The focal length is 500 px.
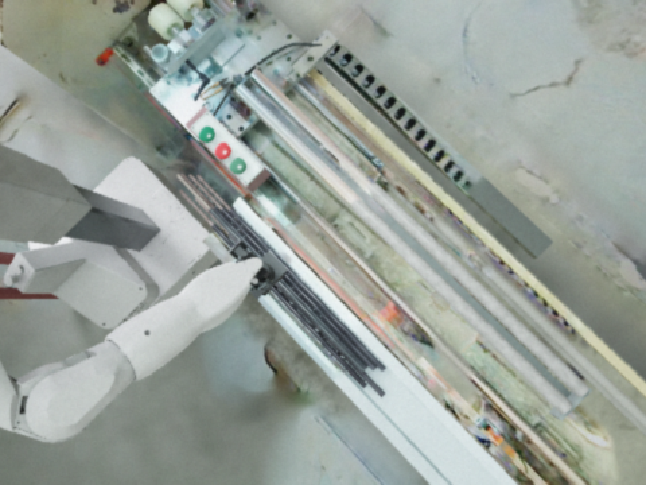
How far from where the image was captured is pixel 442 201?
4.560 ft

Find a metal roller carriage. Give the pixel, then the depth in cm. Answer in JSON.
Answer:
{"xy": [240, 38], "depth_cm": 141.8}

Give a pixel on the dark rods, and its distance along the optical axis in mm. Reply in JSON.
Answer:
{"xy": [329, 311], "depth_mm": 1303}

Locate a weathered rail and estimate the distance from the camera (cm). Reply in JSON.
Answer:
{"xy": [316, 264], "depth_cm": 143.2}

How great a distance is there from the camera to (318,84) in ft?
4.796

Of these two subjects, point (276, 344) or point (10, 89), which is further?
point (10, 89)

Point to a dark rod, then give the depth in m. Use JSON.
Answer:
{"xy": [287, 290], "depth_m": 1.308}

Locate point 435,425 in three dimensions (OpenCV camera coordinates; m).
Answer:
(0.283, 0.458, 1.263)

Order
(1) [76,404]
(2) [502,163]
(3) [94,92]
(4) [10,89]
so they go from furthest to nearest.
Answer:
1. (4) [10,89]
2. (2) [502,163]
3. (3) [94,92]
4. (1) [76,404]

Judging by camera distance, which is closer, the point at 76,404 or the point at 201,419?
the point at 76,404

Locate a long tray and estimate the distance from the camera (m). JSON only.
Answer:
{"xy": [432, 457], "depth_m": 1.255}

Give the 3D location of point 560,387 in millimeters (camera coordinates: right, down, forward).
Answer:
(544, 331, 1149)

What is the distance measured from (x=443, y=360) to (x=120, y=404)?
1452 millimetres

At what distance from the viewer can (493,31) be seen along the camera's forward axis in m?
2.136

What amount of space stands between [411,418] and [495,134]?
1.310 meters

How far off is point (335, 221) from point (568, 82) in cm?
132.5

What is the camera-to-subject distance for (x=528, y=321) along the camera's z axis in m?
1.343

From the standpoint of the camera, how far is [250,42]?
55.65 inches

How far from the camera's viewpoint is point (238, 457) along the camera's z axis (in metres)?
2.053

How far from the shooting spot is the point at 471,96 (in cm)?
211.5

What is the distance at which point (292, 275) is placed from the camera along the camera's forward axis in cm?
132.3

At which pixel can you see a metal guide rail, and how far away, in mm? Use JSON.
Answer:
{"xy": [506, 407], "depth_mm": 1286}

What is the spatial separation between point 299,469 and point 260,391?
1.131 feet
